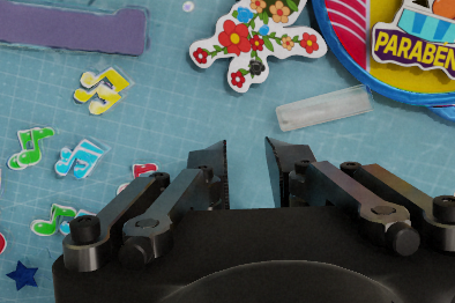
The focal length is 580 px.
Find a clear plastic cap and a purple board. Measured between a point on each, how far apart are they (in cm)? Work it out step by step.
Clear plastic cap: pixel (337, 100), depth ≈ 25.6 cm
Purple board: pixel (131, 23), depth ≈ 25.7 cm
Difference across the image ≈ 9.7 cm
Depth difference = 25.7 - 25.6 = 0.1 cm
Straight-line distance = √(difference across the image² + depth difference²) = √(9.7² + 0.1²) = 9.7 cm
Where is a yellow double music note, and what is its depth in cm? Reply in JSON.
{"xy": [110, 72], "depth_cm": 26.2}
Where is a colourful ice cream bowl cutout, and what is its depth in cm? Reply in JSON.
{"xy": [407, 45], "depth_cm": 25.0}
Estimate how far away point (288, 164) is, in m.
0.185
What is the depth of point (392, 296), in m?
0.102
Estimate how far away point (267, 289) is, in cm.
8.9
